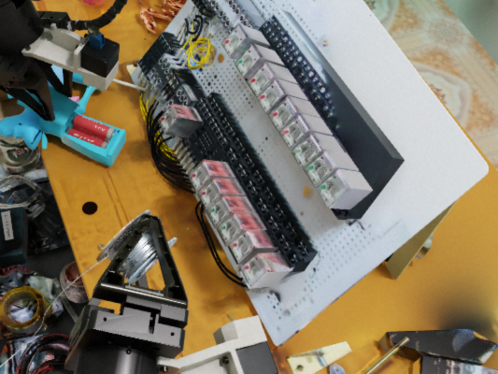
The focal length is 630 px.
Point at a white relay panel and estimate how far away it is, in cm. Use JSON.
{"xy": [295, 217], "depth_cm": 62.7}
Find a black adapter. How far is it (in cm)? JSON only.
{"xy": [5, 236], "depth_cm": 79.8}
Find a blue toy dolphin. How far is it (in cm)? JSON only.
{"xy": [21, 126], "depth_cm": 74.1}
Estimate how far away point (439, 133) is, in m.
0.536
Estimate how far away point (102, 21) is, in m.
0.598
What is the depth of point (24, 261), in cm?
80.6
